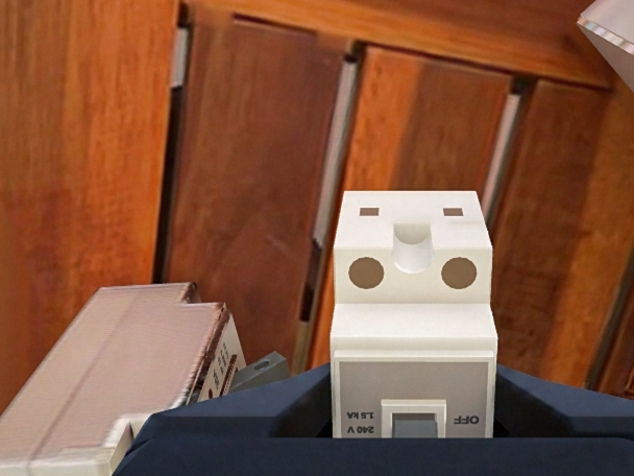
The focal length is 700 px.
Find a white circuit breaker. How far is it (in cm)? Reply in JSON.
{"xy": [390, 310], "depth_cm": 15.2}
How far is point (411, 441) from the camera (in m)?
0.092
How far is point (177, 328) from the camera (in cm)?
20.5
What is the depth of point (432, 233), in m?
0.157
